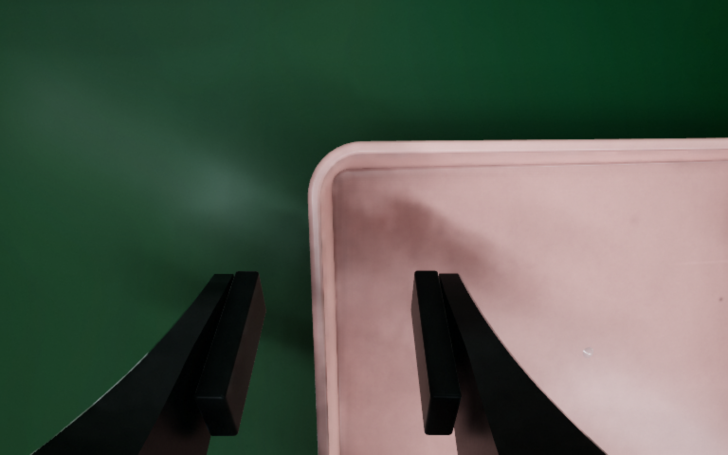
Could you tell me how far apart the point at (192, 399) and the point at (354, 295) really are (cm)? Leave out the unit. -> 12.1
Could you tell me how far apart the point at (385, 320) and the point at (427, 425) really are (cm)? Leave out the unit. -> 11.6
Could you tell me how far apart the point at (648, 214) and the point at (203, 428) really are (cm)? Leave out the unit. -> 23.9
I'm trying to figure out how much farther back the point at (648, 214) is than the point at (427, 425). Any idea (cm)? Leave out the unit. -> 12.4
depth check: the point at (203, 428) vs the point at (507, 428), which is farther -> point at (203, 428)
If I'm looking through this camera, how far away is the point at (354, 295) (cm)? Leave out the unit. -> 22.4
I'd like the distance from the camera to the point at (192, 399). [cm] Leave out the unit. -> 10.9
